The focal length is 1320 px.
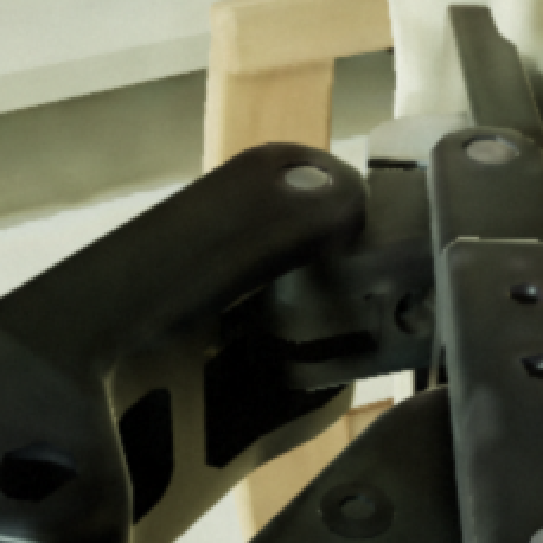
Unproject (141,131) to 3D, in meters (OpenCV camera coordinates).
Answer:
(-0.173, -0.186, 1.763)

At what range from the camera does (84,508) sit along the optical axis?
88mm

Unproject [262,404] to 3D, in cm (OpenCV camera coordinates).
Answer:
(-0.1, 1.3, 13.1)

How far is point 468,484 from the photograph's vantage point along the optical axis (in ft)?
0.281

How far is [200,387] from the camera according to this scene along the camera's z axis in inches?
4.52

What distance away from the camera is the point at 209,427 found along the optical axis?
0.128 m

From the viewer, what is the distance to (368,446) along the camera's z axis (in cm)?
9.7

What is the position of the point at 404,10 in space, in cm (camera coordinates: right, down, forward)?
(1.7, -3.4, 16.9)

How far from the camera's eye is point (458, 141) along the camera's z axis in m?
0.129

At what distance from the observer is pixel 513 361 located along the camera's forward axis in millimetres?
94

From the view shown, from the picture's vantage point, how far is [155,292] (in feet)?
0.353

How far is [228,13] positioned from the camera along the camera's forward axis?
0.614m
